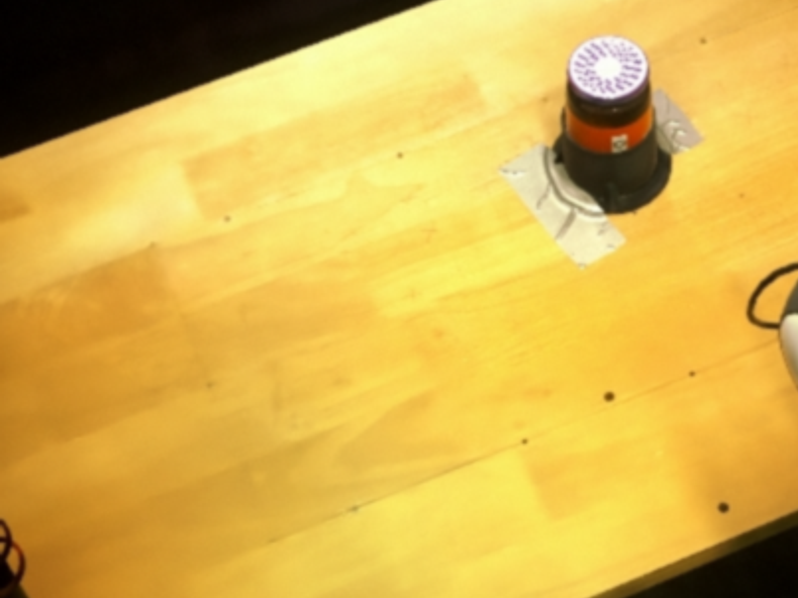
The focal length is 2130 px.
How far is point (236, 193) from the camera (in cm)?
183.3
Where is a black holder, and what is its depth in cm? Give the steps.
Position in the image: (622, 175)
Edges: (554, 159), (671, 159)
Span in pixels = 671 - 554 = 117 px
True span ~ 10.0 cm
Depth = focal length * true span / span in pixels = 2130 * 10.0 / 117 = 182.1 cm
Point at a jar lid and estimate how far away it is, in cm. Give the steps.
Position in the image: (604, 62)
Edges: (566, 71), (648, 71)
Span in pixels = 648 - 566 = 82 px
True span ~ 6.7 cm
Depth = focal length * true span / span in pixels = 2130 * 6.7 / 82 = 174.0 cm
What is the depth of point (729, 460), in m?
1.666
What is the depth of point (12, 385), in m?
1.737
